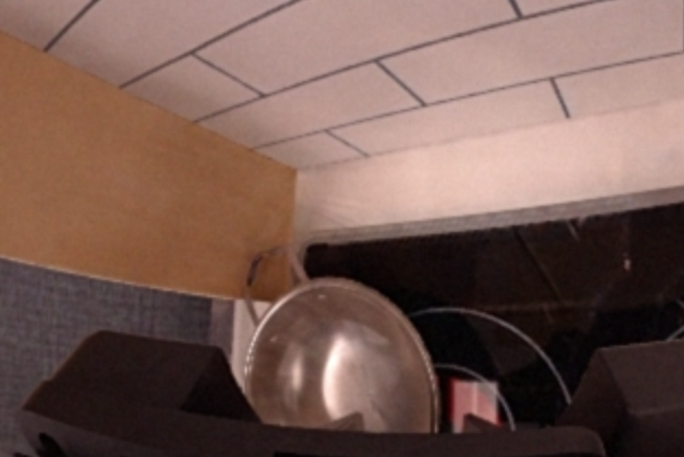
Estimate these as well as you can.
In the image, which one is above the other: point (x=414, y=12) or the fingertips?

point (x=414, y=12)

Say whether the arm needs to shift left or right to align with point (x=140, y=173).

left

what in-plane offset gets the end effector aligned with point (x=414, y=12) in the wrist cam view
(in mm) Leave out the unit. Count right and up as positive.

[-3, 126]

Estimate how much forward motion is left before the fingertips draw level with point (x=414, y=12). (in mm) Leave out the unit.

29

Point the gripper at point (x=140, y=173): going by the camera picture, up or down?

up

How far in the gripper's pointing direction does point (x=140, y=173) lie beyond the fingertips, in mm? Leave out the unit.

47

